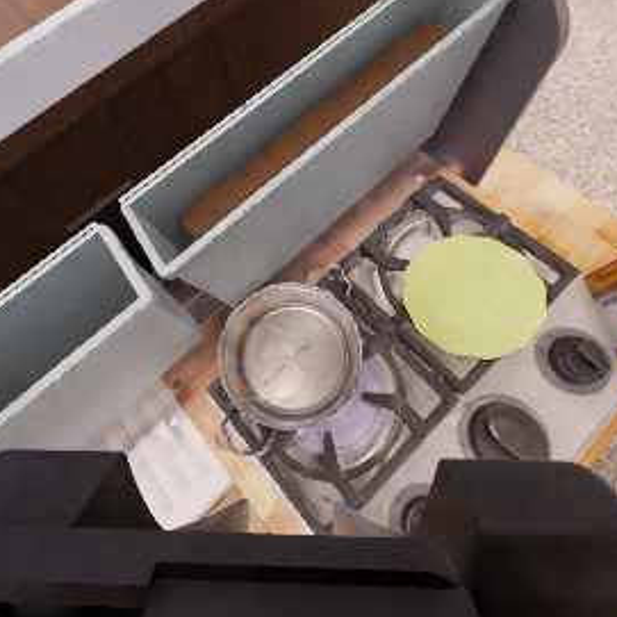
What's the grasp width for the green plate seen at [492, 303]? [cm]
~9.8 centimetres
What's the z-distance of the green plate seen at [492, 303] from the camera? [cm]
~25.0 centimetres
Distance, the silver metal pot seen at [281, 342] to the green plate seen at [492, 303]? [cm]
~15.8 centimetres
